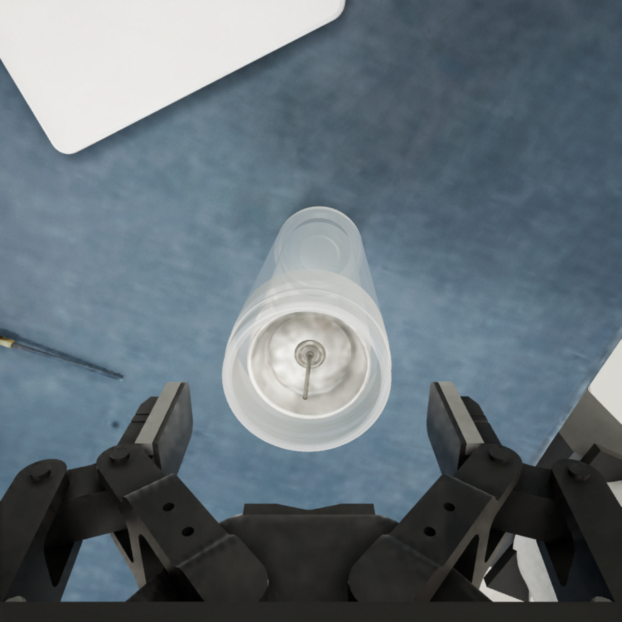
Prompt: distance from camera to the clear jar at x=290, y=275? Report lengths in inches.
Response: 7.5in.

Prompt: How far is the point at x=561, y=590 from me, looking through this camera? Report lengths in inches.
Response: 4.6in.

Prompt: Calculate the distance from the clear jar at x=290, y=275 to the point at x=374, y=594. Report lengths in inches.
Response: 4.9in.

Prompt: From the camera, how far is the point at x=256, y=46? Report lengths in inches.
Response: 11.8in.

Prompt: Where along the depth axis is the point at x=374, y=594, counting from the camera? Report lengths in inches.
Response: 3.4in.

